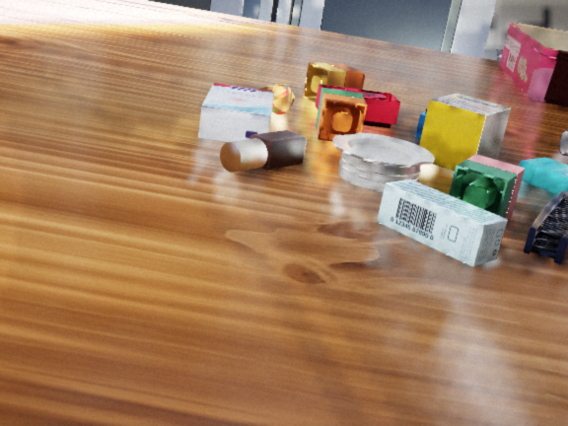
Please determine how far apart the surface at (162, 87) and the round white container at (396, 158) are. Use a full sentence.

The distance of the surface at (162, 87) from the round white container at (396, 158) is about 24.8 centimeters.

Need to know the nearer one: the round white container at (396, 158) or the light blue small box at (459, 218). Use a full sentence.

Between the light blue small box at (459, 218) and the round white container at (396, 158), the nearer to the camera turns out to be the light blue small box.

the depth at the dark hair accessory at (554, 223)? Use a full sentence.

Along the camera's viewing axis, the dark hair accessory at (554, 223) is 45.2 centimeters out.

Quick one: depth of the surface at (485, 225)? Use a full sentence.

Measured from the camera, the surface at (485, 225) is 40.1 centimeters away.

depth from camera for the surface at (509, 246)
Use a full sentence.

Along the camera's viewing axis, the surface at (509, 246) is 44.7 centimeters out.

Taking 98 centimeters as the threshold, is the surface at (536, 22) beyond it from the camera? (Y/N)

Y.

